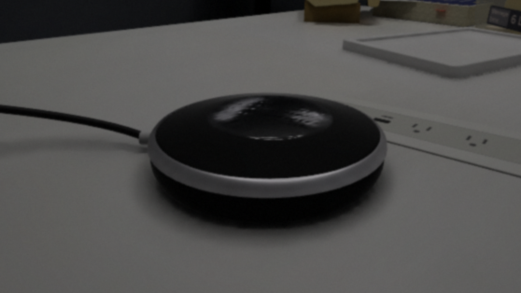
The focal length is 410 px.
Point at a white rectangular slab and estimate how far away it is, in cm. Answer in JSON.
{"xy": [457, 55], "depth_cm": 54.1}
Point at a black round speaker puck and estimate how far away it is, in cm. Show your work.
Location: (327, 144)
Opposite edges: (149, 157), (384, 157)
Size in the image = 384 - 149 = 235 px
Actual size ~ 11.7 cm
Distance from the camera = focal length * actual size / size in the image = 410 * 11.7 / 235 = 20.4 cm
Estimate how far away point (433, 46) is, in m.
0.60
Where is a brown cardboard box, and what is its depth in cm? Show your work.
Location: (321, 2)
Opposite edges: (304, 4), (378, 4)
Size in the image = 378 - 304 = 74 px
Actual size ~ 15.5 cm
Distance from the camera = focal length * actual size / size in the image = 410 * 15.5 / 74 = 85.9 cm
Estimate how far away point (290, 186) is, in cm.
18.1
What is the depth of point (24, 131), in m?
0.28
